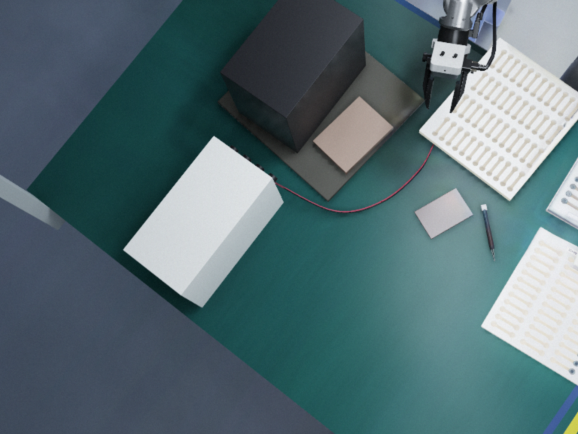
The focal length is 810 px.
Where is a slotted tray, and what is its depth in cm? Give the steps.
Pixel: (497, 120)
Opposite edges: (463, 166), (544, 69)
Apparent span = sqrt((544 - 463)^2 + (166 - 69)^2) = 126 px
Real span: about 24.5 cm
Distance = focal length * real span / apparent span = 810 * 24.5 / 126 = 157.5 cm
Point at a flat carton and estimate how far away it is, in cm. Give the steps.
Pixel: (353, 133)
Opposite edges: (329, 158), (376, 112)
Apparent span = sqrt((376 - 329)^2 + (158 - 112)^2) = 66 px
Real span: about 12.6 cm
Distance = focal length * real span / apparent span = 810 * 12.6 / 66 = 154.6 cm
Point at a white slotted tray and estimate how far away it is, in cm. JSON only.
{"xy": [545, 304], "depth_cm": 143.7}
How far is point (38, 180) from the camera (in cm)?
160.0
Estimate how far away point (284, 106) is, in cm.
136.5
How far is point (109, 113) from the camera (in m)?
1.617
